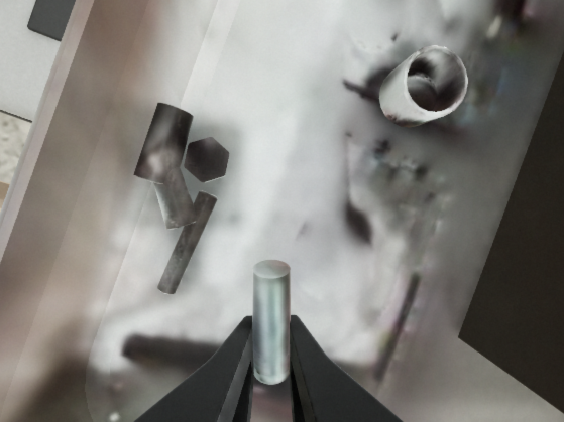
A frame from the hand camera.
From the fingertips, the distance to the small metal ring at column 422, row 98 comes to 4.5 inches.
